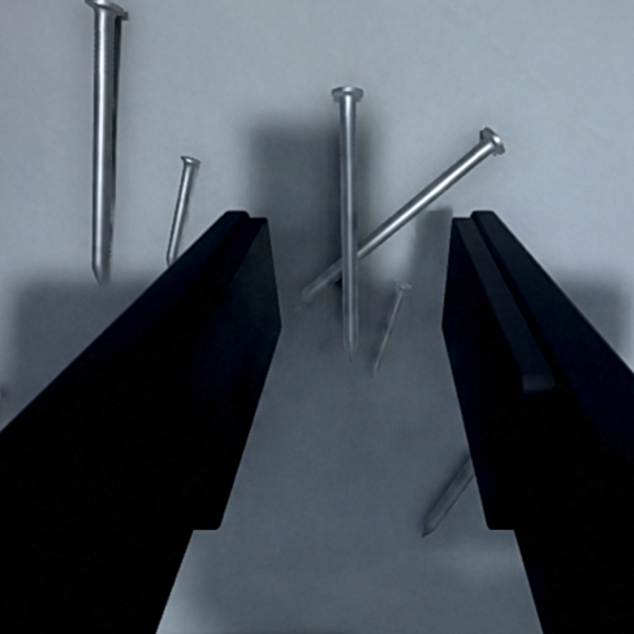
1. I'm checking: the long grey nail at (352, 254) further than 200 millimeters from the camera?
no
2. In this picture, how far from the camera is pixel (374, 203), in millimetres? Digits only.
98
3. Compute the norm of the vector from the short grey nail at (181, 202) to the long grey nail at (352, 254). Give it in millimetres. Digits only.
39
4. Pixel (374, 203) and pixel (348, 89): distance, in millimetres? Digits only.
24
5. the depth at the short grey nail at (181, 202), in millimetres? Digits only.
101
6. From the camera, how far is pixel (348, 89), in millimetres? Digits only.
86
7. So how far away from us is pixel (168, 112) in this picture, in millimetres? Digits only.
99
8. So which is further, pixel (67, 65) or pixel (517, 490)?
pixel (67, 65)
